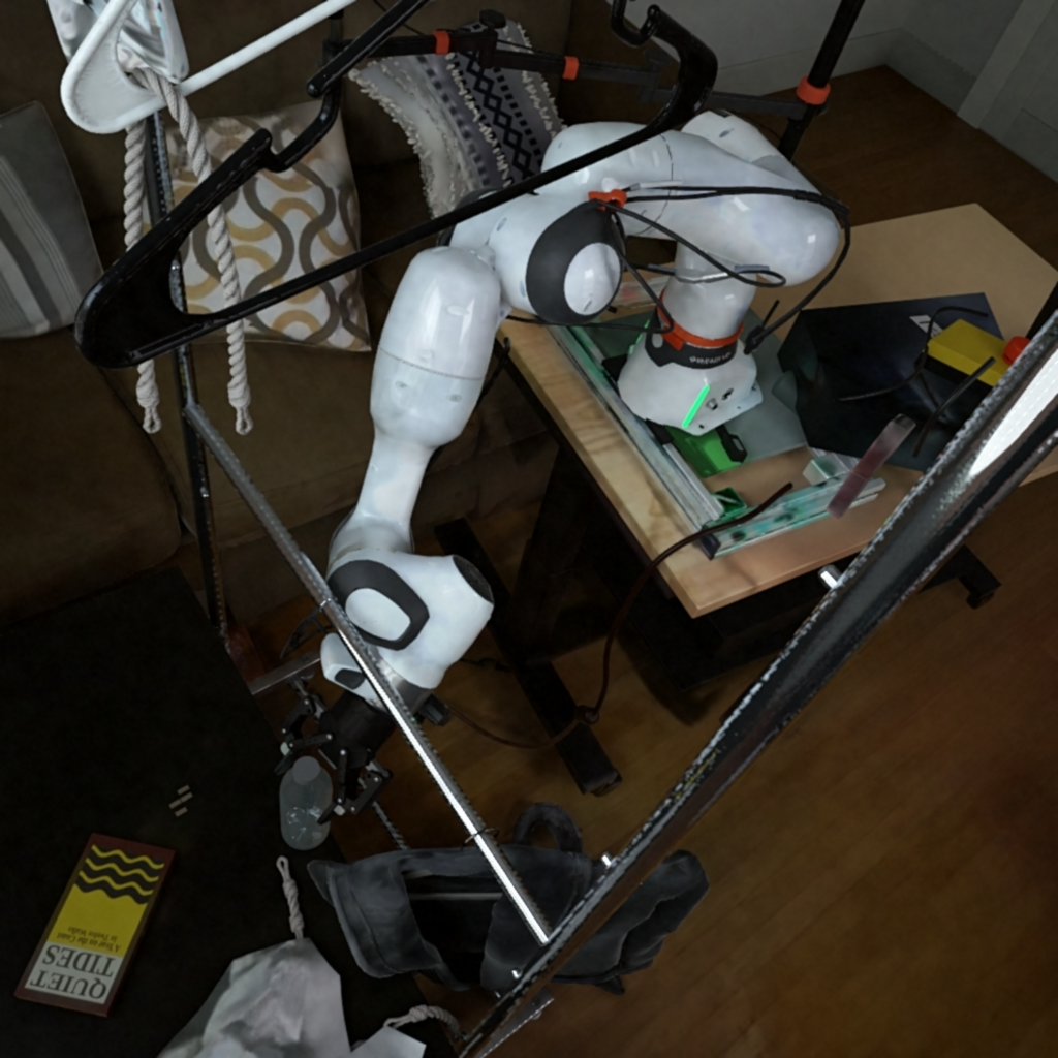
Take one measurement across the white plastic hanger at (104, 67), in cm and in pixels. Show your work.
True size ≈ 5.5 cm
Edge pixels: (93, 26), (121, 130)
Size in pixels = √((121 − 93)² + (130 − 26)²) = 108 px
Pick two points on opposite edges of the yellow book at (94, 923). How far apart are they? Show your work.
True size ≈ 10.7 cm
Edge pixels: (55, 907), (140, 943)
Size in pixels = √((140 − 55)² + (943 − 907)²) = 92 px
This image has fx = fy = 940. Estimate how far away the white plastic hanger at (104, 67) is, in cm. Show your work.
Depth = focal length × true size ÷ size in pixels = 940 × 5.5 ÷ 108 = 47.9 cm
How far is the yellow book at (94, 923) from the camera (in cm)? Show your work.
Depth = focal length × true size ÷ size in pixels = 940 × 10.7 ÷ 92 = 109.3 cm
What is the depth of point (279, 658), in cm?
184.9
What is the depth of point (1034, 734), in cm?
209.3
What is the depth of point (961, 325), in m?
1.362
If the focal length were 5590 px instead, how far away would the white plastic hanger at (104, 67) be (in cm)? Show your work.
Depth = focal length × true size ÷ size in pixels = 5590 × 5.5 ÷ 108 = 284.7 cm
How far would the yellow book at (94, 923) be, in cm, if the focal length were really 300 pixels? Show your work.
Depth = focal length × true size ÷ size in pixels = 300 × 10.7 ÷ 92 = 34.9 cm
